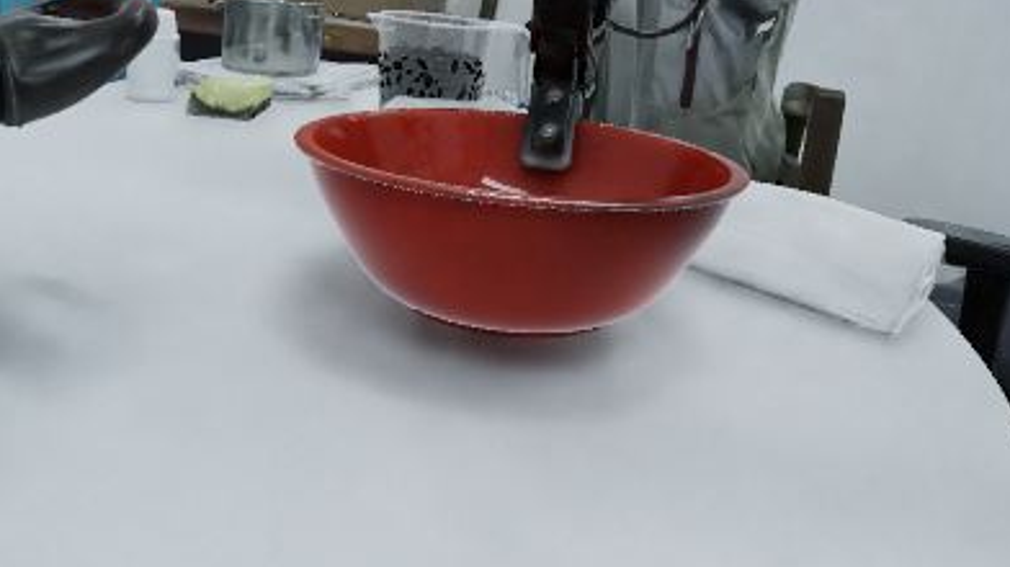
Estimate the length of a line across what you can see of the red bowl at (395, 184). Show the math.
True size ~ 12.1 cm
Opposite edges: (324, 202), (702, 246)
Size in the image = sqrt((702 - 324)**2 + (246 - 202)**2) = 381 px
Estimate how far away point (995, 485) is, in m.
0.240
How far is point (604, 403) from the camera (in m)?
0.275
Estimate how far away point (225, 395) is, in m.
0.248
